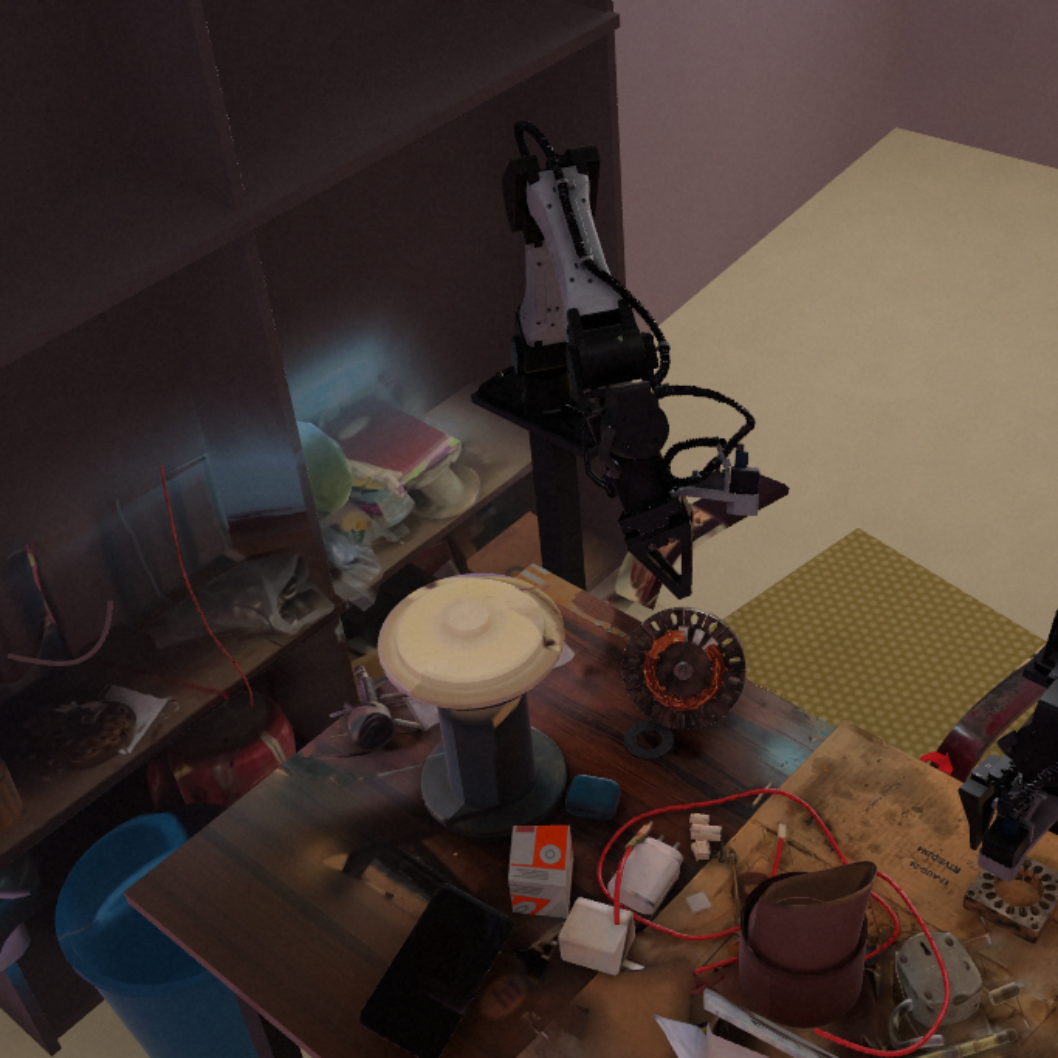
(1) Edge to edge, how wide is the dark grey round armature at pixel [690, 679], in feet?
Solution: 0.4
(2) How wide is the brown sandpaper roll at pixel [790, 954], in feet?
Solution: 0.4
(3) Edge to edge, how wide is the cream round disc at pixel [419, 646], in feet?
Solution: 0.6
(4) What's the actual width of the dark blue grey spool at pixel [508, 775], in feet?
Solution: 0.5
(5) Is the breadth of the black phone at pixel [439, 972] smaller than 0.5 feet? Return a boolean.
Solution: True
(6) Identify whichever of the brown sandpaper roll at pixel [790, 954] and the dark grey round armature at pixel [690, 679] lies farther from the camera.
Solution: dark grey round armature
